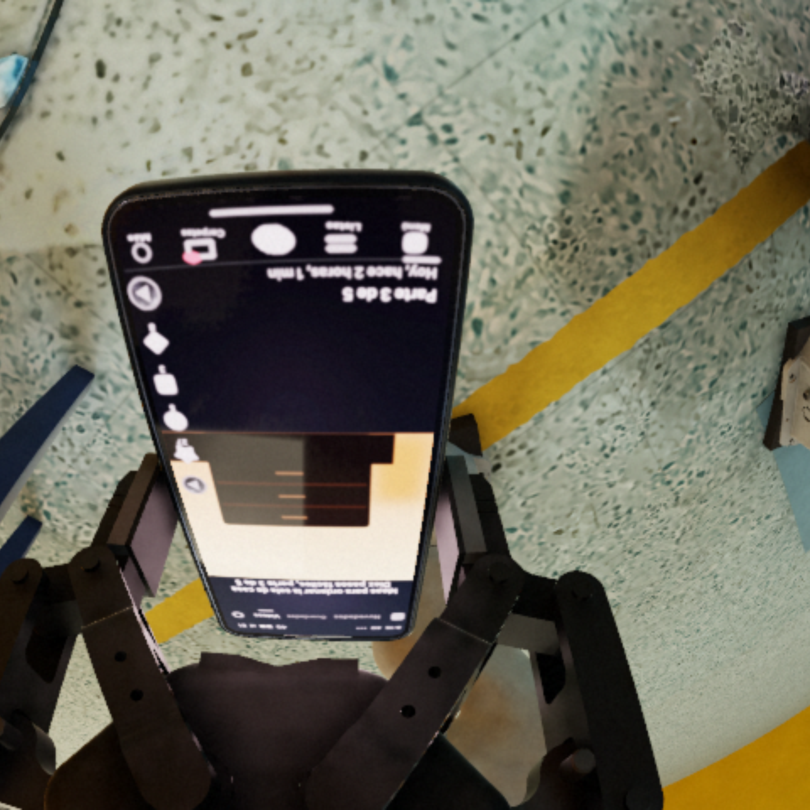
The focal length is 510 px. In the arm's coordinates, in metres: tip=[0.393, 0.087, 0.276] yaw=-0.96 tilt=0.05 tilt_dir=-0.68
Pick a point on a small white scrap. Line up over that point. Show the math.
Small white scrap: at (0, 90)
Spot straight below the gripper: (316, 218)
Gap right in the picture ≈ -0.268 m
Gap up in the picture ≈ 0.152 m
Picture right, in the arm's axes = (cos(yaw), sin(yaw)) = (cos(-0.96), sin(-0.96)) = (0.574, -0.819)
Picture up, in the arm's axes = (-sin(yaw), cos(yaw)) = (0.819, 0.574)
Move = gap right × picture right + gap up × picture up = -0.268 × (0.574, -0.819) + 0.152 × (0.819, 0.574) = (-0.029, 0.307) m
Goal = tip + move = (0.393, 0.087) + (-0.029, 0.307) = (0.364, 0.394) m
Distance to move = √((-0.029)² + 0.307²) = 0.308 m
Lined up before moving (within 0.02 m)? 0.308 ≥ 0.02, so no
